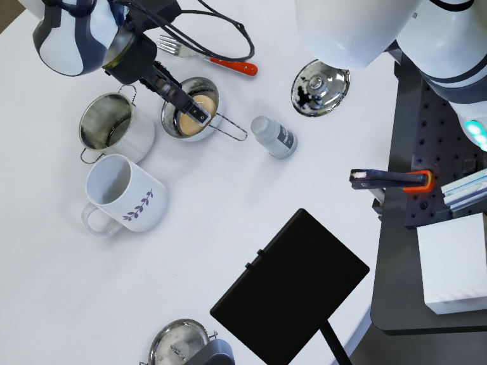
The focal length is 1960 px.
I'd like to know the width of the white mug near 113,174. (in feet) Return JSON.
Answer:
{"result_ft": 0.4}
